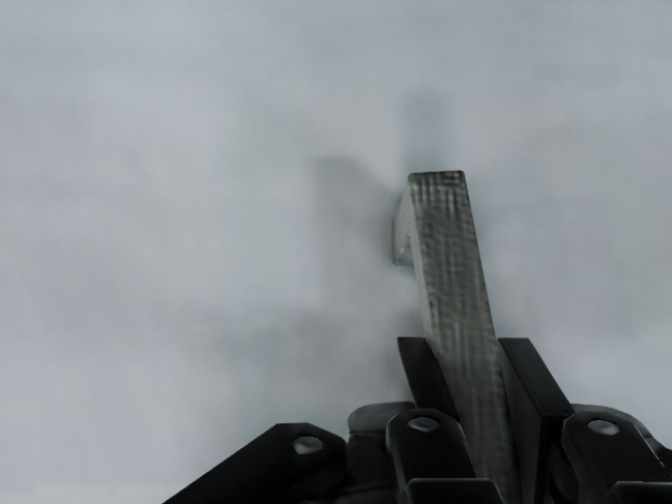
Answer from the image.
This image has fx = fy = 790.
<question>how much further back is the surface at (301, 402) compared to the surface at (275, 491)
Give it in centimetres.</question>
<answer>approximately 7.5 centimeters</answer>
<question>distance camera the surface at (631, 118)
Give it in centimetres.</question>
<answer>approximately 21.4 centimeters</answer>
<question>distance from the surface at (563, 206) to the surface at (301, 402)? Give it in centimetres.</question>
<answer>approximately 8.4 centimeters</answer>
